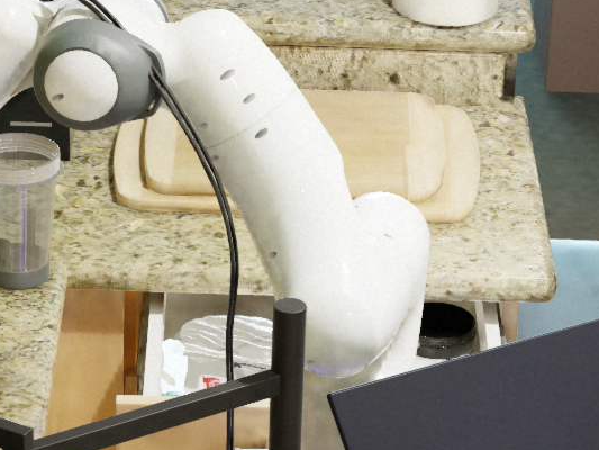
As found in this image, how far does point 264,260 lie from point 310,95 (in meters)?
1.063

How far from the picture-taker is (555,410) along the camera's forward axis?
8.860 feet

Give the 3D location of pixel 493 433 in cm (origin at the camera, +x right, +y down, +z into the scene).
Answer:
(17.2, 18.4, 266.7)

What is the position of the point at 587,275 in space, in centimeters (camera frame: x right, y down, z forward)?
(37.8, 6.6, 396.4)

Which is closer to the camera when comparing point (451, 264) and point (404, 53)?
point (451, 264)

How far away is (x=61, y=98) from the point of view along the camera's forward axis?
274.2 cm

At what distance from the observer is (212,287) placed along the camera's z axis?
3513 millimetres

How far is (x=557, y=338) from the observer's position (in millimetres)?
2724

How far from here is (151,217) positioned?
3.614 meters

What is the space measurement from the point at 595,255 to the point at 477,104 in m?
0.268

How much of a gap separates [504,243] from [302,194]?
82.5cm

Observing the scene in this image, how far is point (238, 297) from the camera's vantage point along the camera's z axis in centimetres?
370.1

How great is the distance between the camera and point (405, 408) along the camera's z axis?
263.7 centimetres

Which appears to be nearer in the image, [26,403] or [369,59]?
[26,403]

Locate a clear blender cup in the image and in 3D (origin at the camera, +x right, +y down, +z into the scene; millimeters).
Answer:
(15,164), at (-325, -69, 3449)

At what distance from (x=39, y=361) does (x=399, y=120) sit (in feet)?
2.346

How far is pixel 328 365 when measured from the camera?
2.779 m

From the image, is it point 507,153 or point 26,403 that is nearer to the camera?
point 26,403
